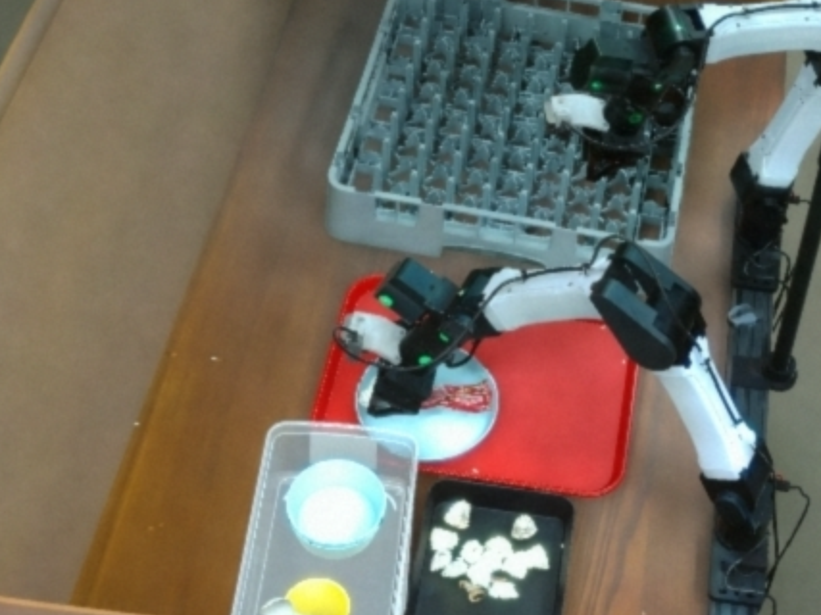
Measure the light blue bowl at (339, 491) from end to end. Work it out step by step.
Physical span: about 12.0 cm
Endpoints: (286, 503), (385, 503)
Span in the image = 385 - 286 = 99 px
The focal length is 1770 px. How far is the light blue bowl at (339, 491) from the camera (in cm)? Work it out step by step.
Distance from the camera = focal length * physical span / span in the image = 1770 * 12.0 / 99 = 214.5 cm
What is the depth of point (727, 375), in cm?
240.8
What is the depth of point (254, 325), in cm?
239.5
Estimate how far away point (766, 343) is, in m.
2.462
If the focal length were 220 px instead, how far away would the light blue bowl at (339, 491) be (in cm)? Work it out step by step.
Distance from the camera = focal length * physical span / span in the image = 220 * 12.0 / 99 = 26.7 cm
